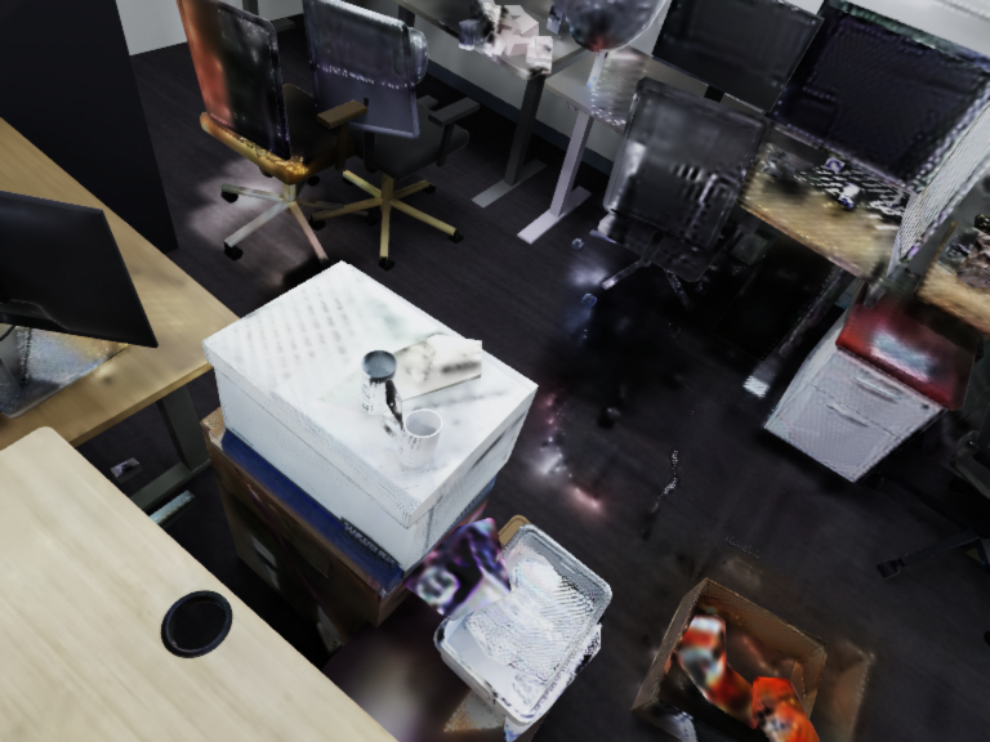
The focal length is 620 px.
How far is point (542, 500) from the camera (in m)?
2.10
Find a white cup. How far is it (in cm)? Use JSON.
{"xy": [374, 381], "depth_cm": 94.8}
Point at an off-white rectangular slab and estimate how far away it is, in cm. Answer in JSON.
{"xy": [436, 357], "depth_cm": 111.0}
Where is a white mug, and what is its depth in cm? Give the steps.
Position in the image: (415, 448)
Edges: (411, 413), (411, 467)
Size in pixels = 467 - 413 = 54 px
Real size ~ 8.6 cm
Distance = focal length * real size / size in pixels = 620 * 8.6 / 54 = 98.7 cm
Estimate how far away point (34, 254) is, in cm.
98.7
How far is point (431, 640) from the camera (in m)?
1.35
